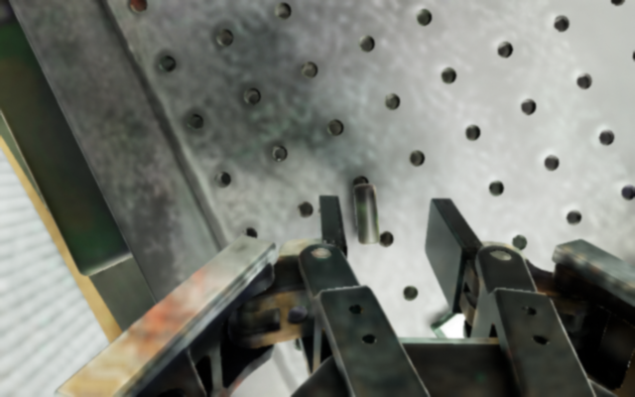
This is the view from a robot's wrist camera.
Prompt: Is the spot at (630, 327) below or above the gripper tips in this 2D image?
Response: below

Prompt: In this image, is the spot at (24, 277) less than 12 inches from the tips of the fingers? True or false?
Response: true

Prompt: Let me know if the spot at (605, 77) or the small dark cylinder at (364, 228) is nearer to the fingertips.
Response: the small dark cylinder at (364, 228)

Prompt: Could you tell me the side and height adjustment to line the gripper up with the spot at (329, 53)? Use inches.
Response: left by 0.7 inches and up by 2.0 inches

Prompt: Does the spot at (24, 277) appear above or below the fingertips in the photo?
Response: below

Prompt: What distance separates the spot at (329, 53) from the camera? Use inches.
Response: approx. 7.9 inches

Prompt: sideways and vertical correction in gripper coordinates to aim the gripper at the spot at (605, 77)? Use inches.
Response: right by 3.8 inches and up by 1.6 inches

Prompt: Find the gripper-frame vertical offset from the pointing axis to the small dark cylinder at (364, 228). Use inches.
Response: down by 0.5 inches

